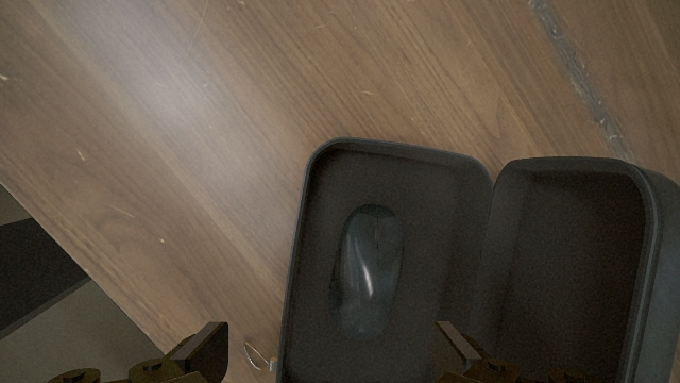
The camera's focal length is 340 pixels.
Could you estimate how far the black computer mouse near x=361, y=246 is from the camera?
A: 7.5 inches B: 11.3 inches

B

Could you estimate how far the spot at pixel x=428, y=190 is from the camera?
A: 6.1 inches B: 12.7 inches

B

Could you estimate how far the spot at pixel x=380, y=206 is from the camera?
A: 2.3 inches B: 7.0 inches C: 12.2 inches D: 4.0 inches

C

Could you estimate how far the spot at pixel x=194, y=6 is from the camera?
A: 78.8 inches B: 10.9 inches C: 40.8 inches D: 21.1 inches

B

